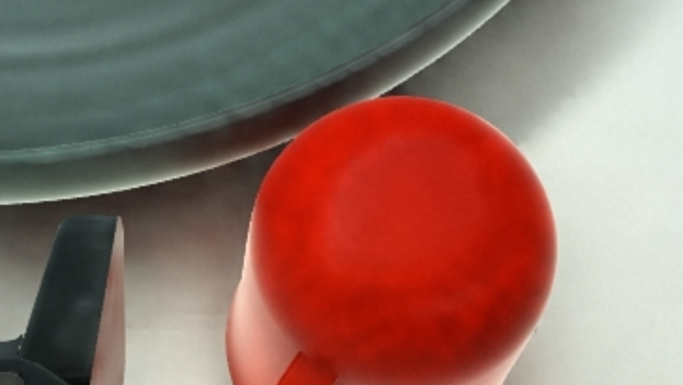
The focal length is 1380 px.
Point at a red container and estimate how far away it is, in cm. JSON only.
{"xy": [383, 226], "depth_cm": 16.8}
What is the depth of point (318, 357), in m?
0.17
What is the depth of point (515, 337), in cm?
17.1
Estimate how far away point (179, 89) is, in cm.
23.5
